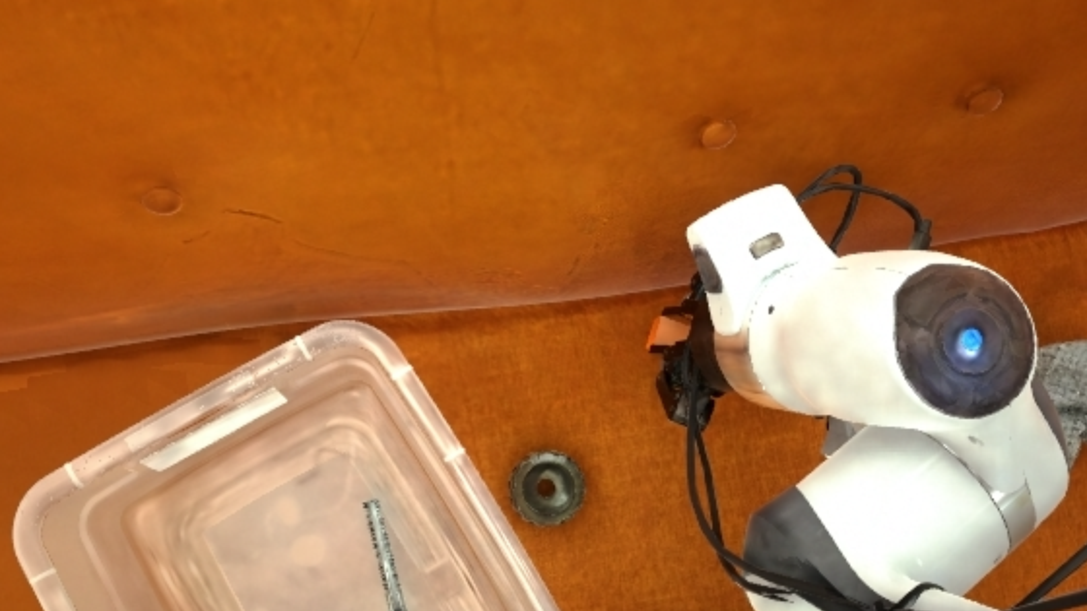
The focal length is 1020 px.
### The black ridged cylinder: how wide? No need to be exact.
6 centimeters

